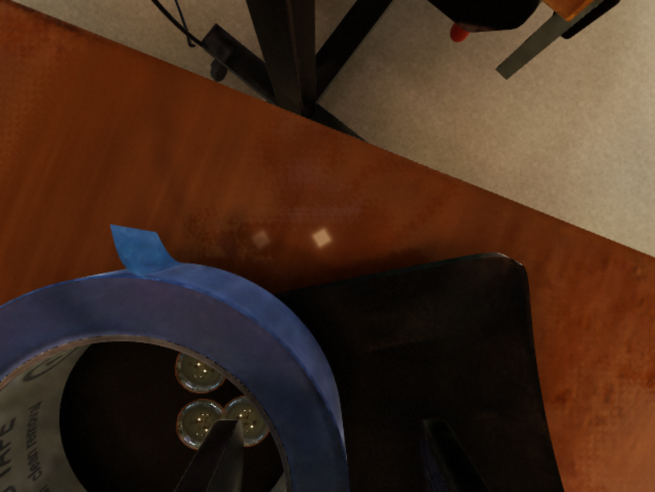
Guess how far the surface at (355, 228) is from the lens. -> 11.3 centimeters
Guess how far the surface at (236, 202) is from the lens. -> 11.2 centimeters
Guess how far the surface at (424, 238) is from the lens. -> 11.4 centimeters
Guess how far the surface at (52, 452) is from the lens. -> 9.0 centimeters
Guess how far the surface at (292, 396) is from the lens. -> 6.7 centimeters
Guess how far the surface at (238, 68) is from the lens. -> 76.6 centimeters
